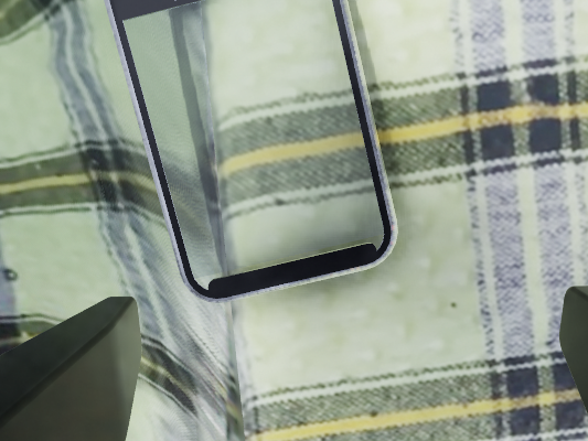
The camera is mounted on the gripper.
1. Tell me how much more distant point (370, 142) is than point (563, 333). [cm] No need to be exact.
5 cm.
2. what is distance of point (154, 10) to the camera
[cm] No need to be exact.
15 cm.
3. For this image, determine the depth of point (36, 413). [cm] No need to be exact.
7 cm.
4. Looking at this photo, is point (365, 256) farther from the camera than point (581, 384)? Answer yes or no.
Yes.
